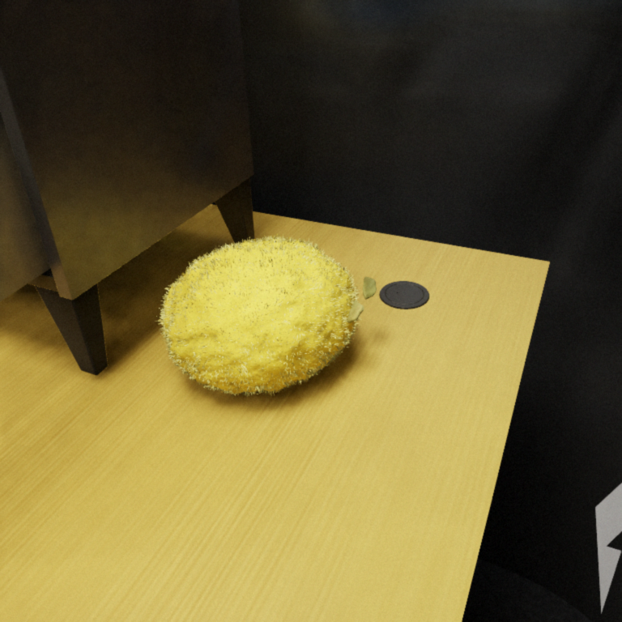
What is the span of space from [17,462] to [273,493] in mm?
200

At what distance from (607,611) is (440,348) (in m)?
0.758

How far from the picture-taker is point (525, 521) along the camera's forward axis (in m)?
1.053

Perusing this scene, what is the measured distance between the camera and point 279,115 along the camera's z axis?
0.803 meters

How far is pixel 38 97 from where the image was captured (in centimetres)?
39.3

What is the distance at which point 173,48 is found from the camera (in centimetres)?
50.2

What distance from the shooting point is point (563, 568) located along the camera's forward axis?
104.7 centimetres

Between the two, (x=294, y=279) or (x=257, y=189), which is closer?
(x=294, y=279)

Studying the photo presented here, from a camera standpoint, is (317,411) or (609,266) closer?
(317,411)

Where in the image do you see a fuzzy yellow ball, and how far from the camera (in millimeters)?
(248, 294), 453 millimeters

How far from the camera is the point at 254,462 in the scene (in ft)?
1.449

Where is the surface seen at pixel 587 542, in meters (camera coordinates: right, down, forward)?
(0.451, 0.377, 0.966)

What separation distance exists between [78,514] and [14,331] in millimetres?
259

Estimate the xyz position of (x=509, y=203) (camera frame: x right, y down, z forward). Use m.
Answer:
(0.270, -0.146, 0.804)

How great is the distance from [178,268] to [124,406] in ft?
0.750

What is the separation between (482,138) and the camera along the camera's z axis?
76.9cm

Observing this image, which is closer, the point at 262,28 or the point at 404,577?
the point at 404,577

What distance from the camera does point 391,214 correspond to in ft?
2.787
